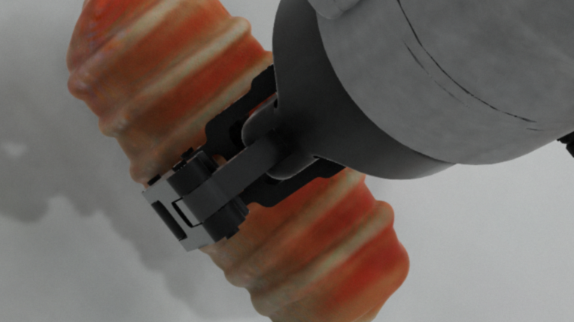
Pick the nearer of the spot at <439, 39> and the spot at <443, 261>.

The spot at <439, 39>, it seems.

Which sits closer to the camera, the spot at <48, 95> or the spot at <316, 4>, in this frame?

The spot at <316, 4> is closer to the camera.

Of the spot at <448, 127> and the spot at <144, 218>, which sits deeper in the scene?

It would be the spot at <144, 218>.

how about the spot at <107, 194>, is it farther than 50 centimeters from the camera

yep

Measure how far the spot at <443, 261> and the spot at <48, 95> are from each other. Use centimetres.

They're about 17 centimeters apart.

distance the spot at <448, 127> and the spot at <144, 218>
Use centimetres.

I'd say 25 centimeters.

